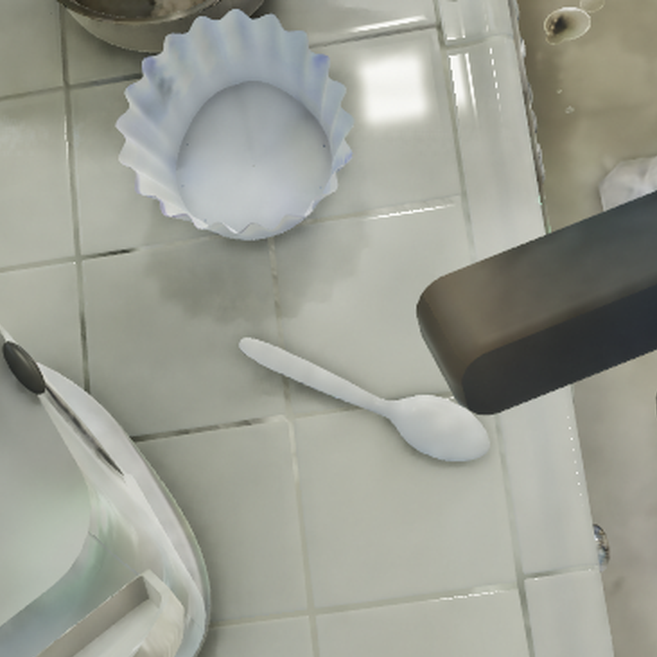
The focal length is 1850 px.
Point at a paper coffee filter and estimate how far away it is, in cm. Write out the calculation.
Location: (232, 85)
Edges: (143, 73), (337, 180)
Span in pixels = √((337 - 143)² + (180 - 73)²) = 222 px
Physical span ≈ 12.4 cm
Depth = focal length × physical span / span in pixels = 1850 × 12.4 / 222 = 103.3 cm
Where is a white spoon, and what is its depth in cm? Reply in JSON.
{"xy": [456, 435], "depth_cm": 98.9}
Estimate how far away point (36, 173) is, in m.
1.097
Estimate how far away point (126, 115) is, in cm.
102.2
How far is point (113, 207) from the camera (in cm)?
108.0
